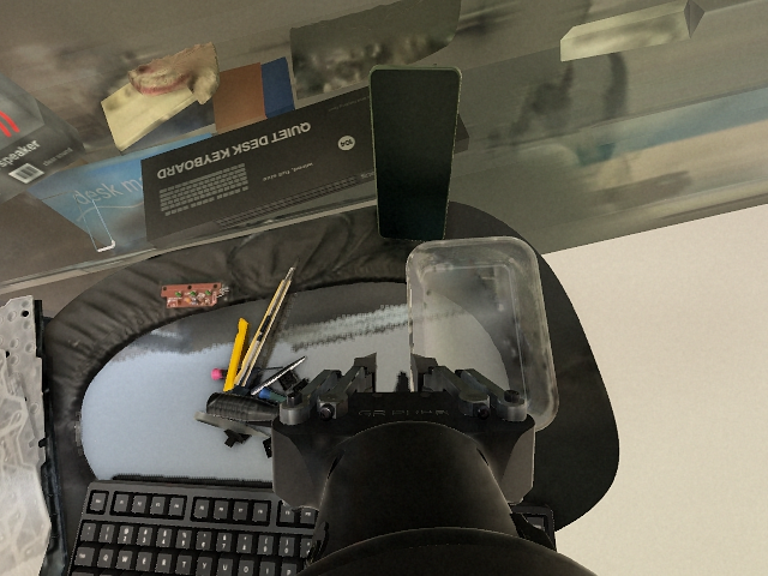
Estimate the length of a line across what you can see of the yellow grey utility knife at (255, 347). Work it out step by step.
True size ≈ 12.2 cm
Opposite edges: (238, 394), (282, 281)
Size in the image = √((282 − 238)² + (394 − 281)²) = 121 px
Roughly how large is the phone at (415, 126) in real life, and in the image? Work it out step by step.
True size ≈ 16.0 cm
Opposite edges: (415, 64), (415, 241)
Size in the image = 241 − 64 = 177 px
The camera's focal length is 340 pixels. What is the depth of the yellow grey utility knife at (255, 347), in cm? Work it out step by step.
Distance = focal length × true size ÷ size in the image = 340 × 12.2 ÷ 121 = 34.3 cm
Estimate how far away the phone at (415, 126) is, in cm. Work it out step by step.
Distance = focal length × true size ÷ size in the image = 340 × 16.0 ÷ 177 = 30.7 cm
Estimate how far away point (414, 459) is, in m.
0.07
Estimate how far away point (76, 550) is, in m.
0.31
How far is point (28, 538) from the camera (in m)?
0.31
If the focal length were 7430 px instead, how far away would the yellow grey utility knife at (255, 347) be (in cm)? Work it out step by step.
Distance = focal length × true size ÷ size in the image = 7430 × 12.2 ÷ 121 = 749.1 cm
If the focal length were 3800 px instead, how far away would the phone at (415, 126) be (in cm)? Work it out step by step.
Distance = focal length × true size ÷ size in the image = 3800 × 16.0 ÷ 177 = 343.5 cm
